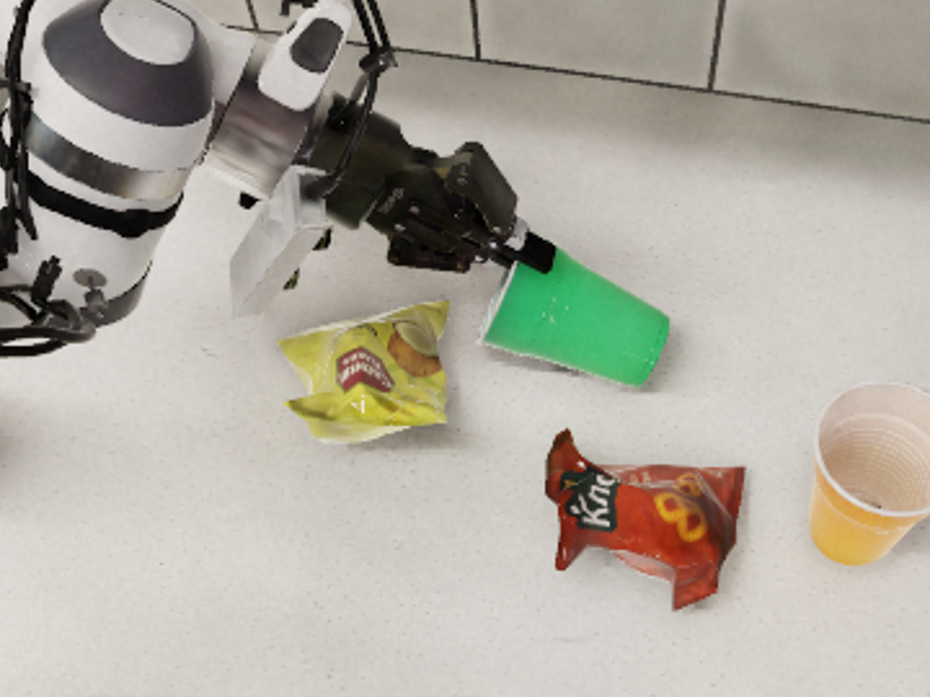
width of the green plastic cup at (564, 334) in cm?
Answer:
7.0
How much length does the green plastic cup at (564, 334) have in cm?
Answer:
12.4
